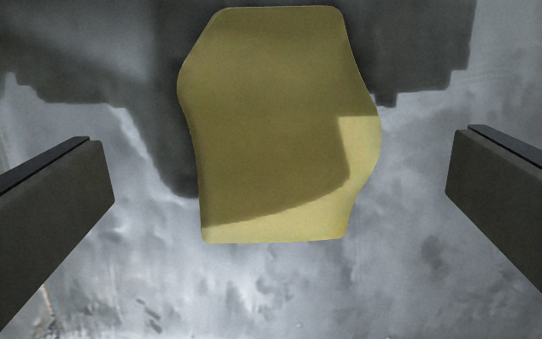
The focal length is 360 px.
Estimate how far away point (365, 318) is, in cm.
18.3
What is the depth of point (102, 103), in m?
0.141
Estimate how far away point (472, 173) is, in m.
0.078
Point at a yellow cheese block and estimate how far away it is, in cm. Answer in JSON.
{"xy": [258, 85], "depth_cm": 12.0}
